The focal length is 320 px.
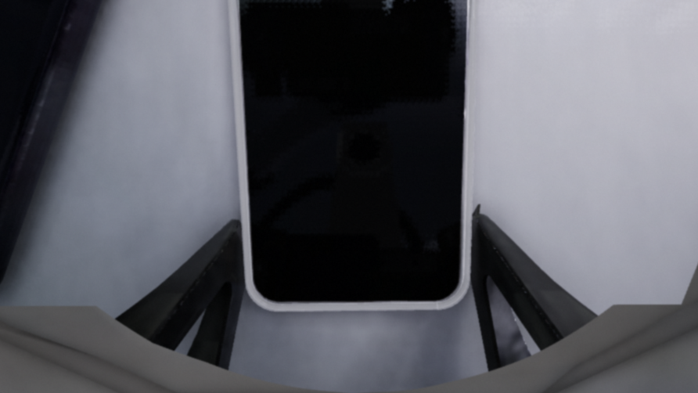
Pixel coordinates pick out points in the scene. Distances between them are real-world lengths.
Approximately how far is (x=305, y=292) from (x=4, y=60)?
0.12 m

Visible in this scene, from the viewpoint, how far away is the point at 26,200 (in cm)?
11.5

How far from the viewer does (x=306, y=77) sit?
0.326 ft

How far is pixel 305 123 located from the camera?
101mm

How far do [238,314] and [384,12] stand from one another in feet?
0.34

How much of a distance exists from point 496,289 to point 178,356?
0.10 m

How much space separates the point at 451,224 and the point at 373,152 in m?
0.04

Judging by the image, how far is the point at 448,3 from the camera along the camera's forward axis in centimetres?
9.4

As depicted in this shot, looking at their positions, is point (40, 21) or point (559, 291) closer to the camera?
point (559, 291)

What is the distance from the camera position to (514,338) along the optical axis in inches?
3.65

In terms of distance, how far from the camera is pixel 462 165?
101 mm

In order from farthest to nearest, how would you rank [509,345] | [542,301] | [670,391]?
[509,345] → [542,301] → [670,391]

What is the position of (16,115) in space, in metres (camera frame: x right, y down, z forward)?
(-0.104, -0.026, 0.105)

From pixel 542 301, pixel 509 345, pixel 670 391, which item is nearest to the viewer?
pixel 670 391

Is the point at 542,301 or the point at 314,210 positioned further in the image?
the point at 314,210

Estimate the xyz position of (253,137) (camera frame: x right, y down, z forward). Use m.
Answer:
(-0.030, -0.019, 0.103)

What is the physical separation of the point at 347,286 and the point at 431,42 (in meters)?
0.08

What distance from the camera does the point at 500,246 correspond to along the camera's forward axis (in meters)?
0.09

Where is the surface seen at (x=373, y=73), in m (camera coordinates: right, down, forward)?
(0.008, -0.038, 0.098)

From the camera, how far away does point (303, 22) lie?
97 mm

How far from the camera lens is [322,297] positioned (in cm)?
10.9

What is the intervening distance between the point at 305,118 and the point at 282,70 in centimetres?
1.6

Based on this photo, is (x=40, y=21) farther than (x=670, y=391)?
Yes
